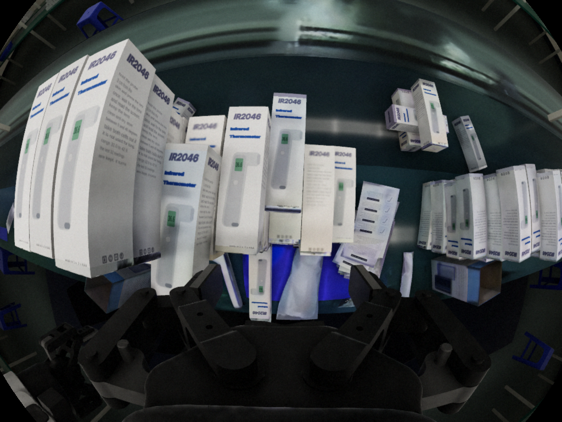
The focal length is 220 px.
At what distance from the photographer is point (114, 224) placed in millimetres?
124

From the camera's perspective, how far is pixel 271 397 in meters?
0.043

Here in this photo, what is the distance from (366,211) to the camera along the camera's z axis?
43.6cm

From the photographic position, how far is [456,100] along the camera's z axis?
52.3cm

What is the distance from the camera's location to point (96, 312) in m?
0.833

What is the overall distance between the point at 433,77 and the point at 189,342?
2.851 feet

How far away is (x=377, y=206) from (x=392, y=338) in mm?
727

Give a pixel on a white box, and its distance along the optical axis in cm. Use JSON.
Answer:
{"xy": [238, 156], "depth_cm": 23.9}

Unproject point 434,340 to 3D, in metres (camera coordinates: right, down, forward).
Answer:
(0.060, 0.050, 0.062)

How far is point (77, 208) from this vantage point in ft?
0.323

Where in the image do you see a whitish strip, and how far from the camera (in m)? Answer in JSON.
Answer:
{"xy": [404, 290], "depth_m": 0.487}

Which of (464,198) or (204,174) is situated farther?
(464,198)

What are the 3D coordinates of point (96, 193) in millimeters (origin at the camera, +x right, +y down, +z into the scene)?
(-115, -11, 106)

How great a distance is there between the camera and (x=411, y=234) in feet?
1.666

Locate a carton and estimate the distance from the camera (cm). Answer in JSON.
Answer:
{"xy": [82, 231], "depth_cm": 9.8}

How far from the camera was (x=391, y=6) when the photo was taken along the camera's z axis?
0.535 meters

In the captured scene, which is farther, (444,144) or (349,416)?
(444,144)

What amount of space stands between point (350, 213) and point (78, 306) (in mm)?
1504

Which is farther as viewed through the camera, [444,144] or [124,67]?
[444,144]

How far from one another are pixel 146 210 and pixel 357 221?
1.277 ft
